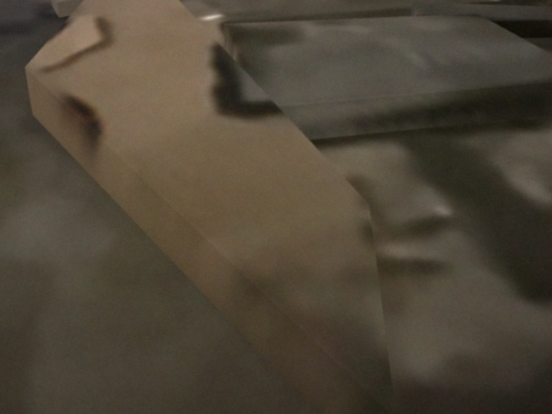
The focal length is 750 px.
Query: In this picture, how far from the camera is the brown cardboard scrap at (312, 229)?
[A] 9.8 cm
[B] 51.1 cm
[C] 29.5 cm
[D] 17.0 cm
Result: C
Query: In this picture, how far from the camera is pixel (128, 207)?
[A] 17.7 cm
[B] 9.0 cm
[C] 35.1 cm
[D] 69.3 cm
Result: C
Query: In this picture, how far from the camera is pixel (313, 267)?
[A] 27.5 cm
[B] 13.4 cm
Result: A
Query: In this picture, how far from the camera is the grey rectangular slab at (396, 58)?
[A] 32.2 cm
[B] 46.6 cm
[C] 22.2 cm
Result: B
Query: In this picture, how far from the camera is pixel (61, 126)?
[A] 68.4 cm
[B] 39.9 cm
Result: B
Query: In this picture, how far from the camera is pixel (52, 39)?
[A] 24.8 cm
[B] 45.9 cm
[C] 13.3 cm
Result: B
